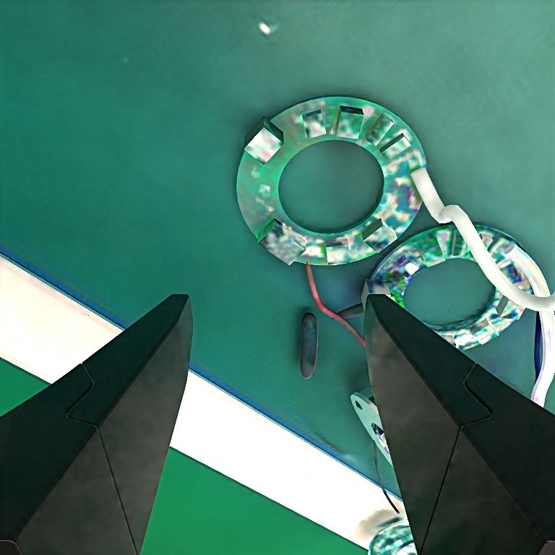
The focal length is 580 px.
Given pixel (375, 391) and the green ring board at (253, 178), the farther one from the lens is the green ring board at (253, 178).
In the comparison between pixel (462, 359) and pixel (243, 529), the closer to the camera is pixel (462, 359).
The scene depth at pixel (483, 59) is 15.6 cm.
